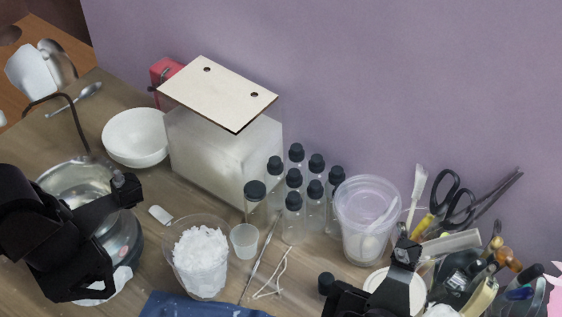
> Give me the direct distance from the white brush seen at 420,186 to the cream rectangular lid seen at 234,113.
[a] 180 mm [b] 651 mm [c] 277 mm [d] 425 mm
c
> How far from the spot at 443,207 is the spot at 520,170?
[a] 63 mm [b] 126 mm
b
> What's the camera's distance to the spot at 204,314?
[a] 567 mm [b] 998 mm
b
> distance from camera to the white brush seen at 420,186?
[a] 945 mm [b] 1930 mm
a
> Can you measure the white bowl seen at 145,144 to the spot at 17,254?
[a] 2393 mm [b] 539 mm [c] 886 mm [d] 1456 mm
b
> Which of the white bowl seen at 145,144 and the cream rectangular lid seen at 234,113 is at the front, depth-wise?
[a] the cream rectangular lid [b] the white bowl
a
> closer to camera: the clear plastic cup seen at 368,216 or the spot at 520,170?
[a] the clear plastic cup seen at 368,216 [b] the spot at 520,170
b
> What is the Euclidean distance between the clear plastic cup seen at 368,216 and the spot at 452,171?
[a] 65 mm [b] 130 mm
b
